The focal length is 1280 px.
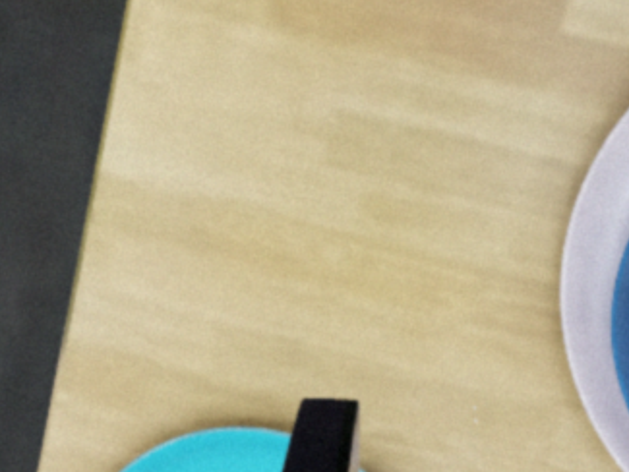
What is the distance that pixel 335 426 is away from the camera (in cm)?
14.5

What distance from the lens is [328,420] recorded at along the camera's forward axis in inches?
5.78

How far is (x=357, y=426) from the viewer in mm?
150

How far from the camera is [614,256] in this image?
21.54 inches

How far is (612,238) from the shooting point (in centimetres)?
54.6
